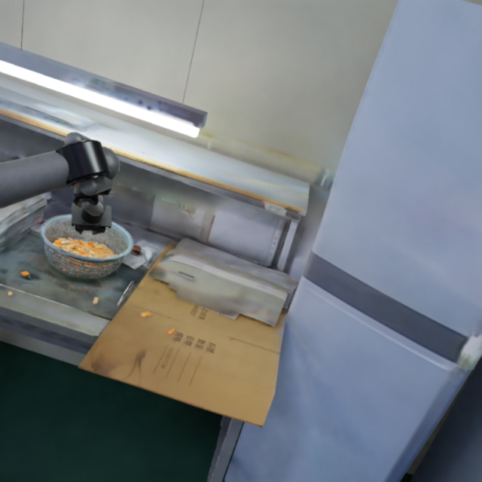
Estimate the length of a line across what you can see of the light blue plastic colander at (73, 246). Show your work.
Physical span ≈ 23.3 cm
Opposite edges: (43, 241), (127, 255)
Span in pixels = √((127 - 43)² + (255 - 241)²) = 85 px
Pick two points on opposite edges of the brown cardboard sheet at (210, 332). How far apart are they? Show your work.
Physical span ≈ 45.2 cm
Opposite edges: (124, 304), (279, 355)
Span in pixels = √((279 - 124)² + (355 - 304)²) = 163 px
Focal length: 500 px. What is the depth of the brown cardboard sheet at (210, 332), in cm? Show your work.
Depth = focal length · physical span / span in pixels = 500 · 45.2 / 163 = 138.7 cm
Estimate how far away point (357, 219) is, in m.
1.327
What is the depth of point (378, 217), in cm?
129.0
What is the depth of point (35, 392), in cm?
201.8
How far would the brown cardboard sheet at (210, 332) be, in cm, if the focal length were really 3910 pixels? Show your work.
Depth = focal length · physical span / span in pixels = 3910 · 45.2 / 163 = 1084.2 cm
